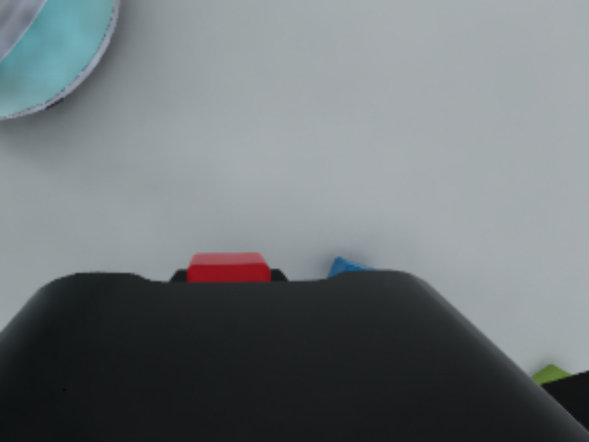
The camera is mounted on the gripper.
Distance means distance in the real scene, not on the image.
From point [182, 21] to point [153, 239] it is 4 inches.
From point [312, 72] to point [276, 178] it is 2 inches.
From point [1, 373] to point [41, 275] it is 9 inches.
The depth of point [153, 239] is 9 inches.
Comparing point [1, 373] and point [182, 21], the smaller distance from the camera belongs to point [1, 373].
